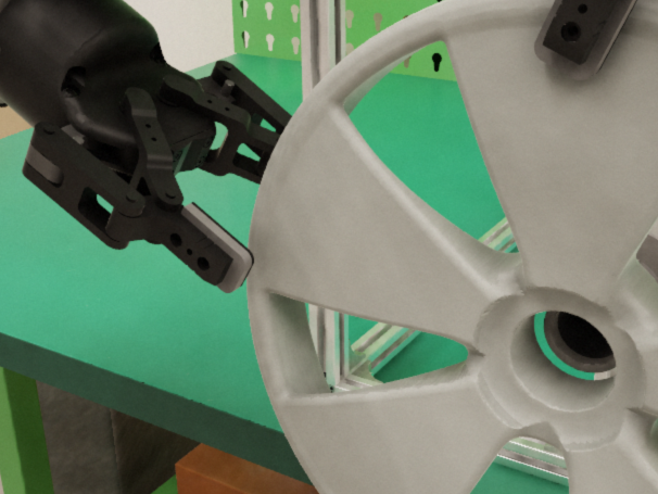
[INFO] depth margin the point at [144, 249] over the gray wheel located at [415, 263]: 54.4 centimeters
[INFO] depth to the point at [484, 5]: 34.9 centimeters
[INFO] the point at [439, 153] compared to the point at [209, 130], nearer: the point at [209, 130]
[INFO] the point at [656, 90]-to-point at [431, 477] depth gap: 10.8 centimeters
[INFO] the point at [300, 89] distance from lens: 146.9 centimeters
